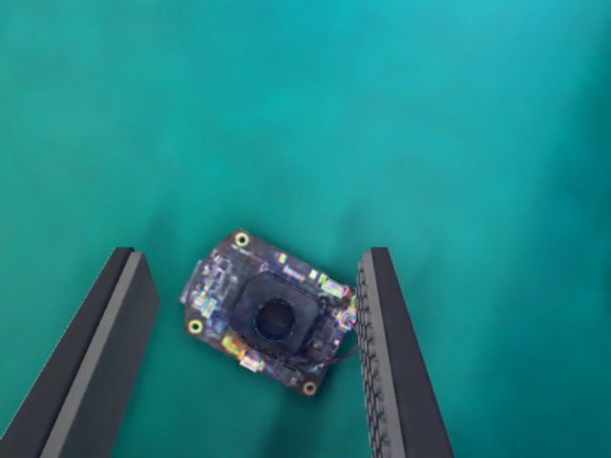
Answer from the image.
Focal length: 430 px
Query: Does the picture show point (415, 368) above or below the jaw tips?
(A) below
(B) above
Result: A
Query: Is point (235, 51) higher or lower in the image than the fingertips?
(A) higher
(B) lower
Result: A
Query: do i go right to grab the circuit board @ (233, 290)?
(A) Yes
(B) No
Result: B
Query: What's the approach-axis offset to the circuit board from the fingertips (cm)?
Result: 1 cm.
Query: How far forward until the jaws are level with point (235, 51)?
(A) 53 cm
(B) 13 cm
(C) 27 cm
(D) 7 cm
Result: D
